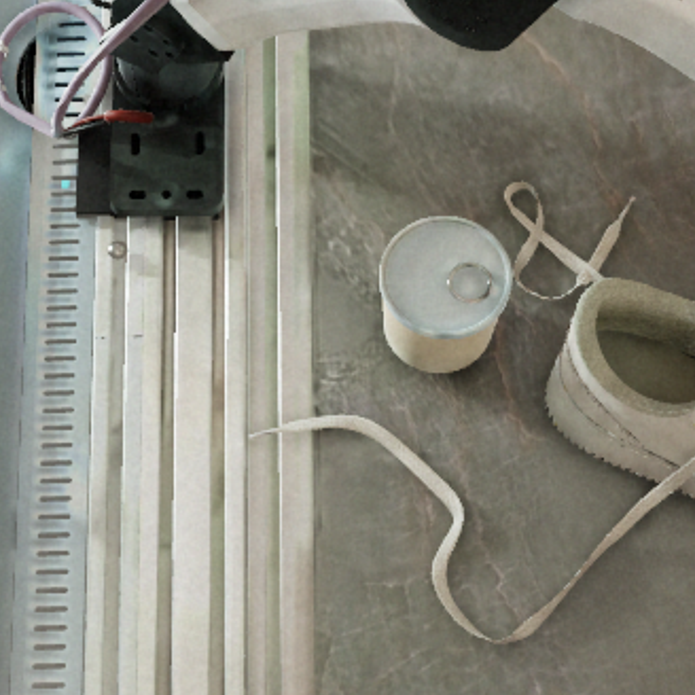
(1) How far into the scene is the lace seen at column 568, row 259, counting from the camera? In centimeters, please.
Solution: 151
(2) How far does the point at column 304, row 437 lie from the point of view of this shot? In centimeters, please.
Solution: 149
(3) Compute the depth of the cylindrical container seen at column 469, row 276 in camera coordinates. In centimeters, please.
Solution: 142
(4) Looking at this photo, what's the depth of the point at column 577, row 494? In centimeters, please.
Solution: 145
(5) need distance the lace seen at column 568, row 259 to the cylindrical container seen at column 469, row 276
In centimeters, please.
Solution: 11
(6) Depth reading at the point at column 238, row 660? In centimeters, please.
Solution: 141
(7) How far is the point at column 287, row 265 located from the point at column 238, row 660? In centimeters, please.
Solution: 26
(8) How far does the camera sit from the point at column 554, row 528? In centimeters, please.
Solution: 144
